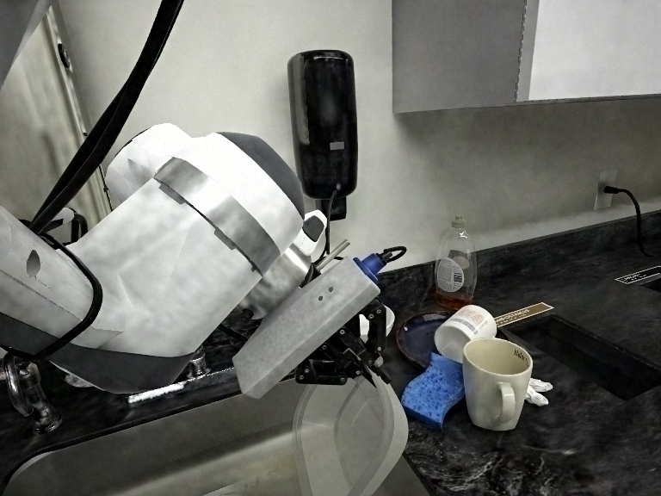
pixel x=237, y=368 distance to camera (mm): 294
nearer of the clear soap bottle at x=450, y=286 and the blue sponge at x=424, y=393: blue sponge
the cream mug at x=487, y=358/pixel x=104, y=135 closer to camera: pixel x=104, y=135
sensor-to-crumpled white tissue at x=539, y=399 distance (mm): 568
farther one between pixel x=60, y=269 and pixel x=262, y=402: pixel x=262, y=402
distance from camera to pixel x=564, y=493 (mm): 440
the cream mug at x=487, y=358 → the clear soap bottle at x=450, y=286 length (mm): 291
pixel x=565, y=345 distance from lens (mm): 819
